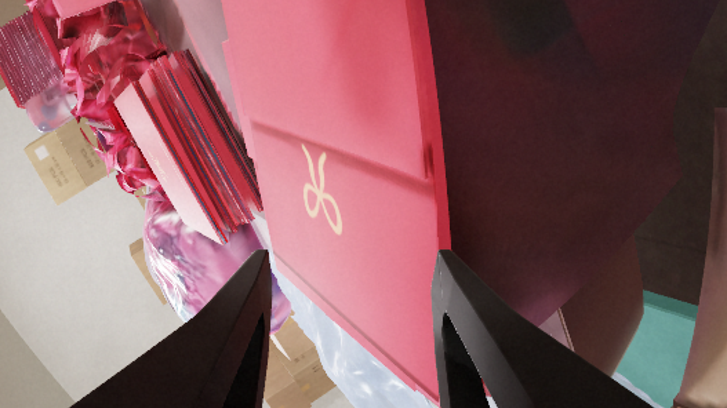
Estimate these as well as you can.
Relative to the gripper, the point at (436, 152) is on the right.
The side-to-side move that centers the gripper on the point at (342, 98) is 0.1 inches left.
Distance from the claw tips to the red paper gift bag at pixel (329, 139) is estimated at 2.2 inches.
